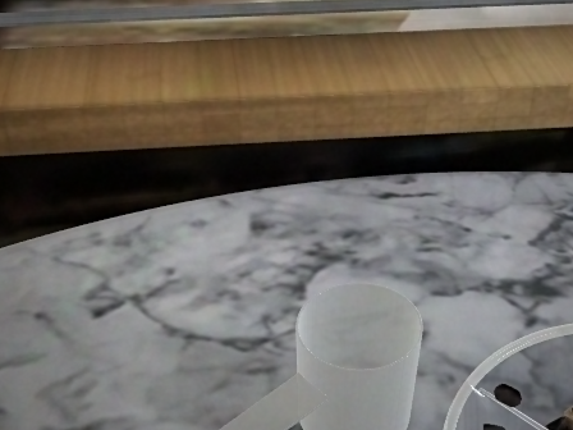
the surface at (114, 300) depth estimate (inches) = 16.2
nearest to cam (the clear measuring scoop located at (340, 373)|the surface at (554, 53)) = clear measuring scoop located at (340, 373)
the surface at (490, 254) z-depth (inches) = 17.2
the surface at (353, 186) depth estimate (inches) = 19.0
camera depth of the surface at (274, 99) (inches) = 17.9
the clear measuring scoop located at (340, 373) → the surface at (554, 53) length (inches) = 10.6
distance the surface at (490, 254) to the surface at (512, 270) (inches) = 0.6
